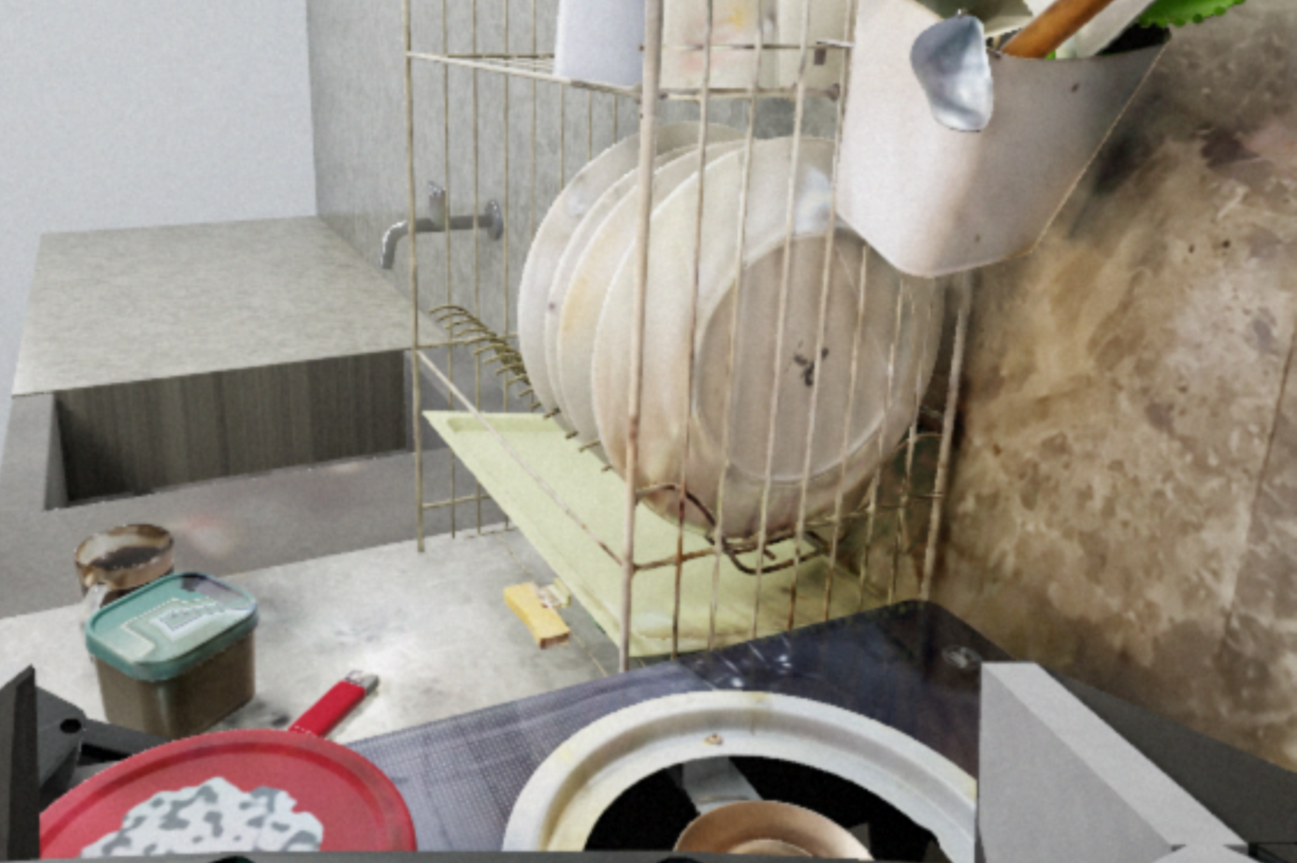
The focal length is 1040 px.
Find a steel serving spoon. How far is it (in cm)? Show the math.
Pixel: (945, 63)
Edge pixels: (916, 80), (987, 67)
Span in the image = √((987 − 916)² + (80 − 67)²) = 72 px
Actual span ≈ 2.7 cm
Depth = focal length × actual span ÷ span in the image = 1040 × 2.7 ÷ 72 = 39.0 cm
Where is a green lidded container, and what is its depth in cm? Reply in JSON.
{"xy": [214, 701], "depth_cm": 72.1}
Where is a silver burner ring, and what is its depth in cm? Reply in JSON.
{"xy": [750, 715], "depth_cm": 48.9}
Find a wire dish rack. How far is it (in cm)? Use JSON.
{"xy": [537, 608], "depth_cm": 62.8}
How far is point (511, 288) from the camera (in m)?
1.317
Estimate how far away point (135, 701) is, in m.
0.697
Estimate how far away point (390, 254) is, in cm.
129.3
